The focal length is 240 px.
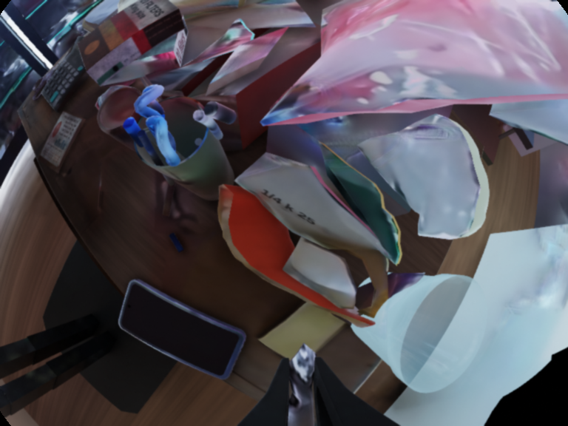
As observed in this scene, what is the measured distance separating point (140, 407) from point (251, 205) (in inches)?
41.17

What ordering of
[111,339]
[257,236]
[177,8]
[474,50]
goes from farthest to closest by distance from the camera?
[111,339] → [257,236] → [177,8] → [474,50]

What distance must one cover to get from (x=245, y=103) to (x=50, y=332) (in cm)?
83.7

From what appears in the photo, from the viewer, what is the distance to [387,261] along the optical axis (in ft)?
0.69

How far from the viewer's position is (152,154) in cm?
15.0

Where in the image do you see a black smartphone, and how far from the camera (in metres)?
(137, 316), 0.250 metres

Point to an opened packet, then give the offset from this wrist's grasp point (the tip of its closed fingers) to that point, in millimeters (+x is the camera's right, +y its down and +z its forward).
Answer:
(262, 208), offset (-29, -80, 122)

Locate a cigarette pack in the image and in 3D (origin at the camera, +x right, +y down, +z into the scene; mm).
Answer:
[145, 33], at (-109, -141, 128)

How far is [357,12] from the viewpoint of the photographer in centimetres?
17.1

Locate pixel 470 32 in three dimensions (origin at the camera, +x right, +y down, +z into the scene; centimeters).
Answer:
(12.9, -12.5, 9.4)

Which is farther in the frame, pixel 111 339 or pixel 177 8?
pixel 111 339

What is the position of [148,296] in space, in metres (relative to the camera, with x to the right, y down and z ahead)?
(-0.172, 0.106, 0.257)

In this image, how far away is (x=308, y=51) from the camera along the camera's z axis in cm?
20.8

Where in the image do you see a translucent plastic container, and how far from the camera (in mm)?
[450,309], 219 mm

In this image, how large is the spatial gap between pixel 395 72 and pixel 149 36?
0.609 ft

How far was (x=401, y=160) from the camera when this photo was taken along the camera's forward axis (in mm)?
156

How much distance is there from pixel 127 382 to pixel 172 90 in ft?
3.41

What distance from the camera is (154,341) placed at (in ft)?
0.81

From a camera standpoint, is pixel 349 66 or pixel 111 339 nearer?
pixel 349 66

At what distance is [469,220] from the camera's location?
12.5cm

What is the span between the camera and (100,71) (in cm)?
12.5
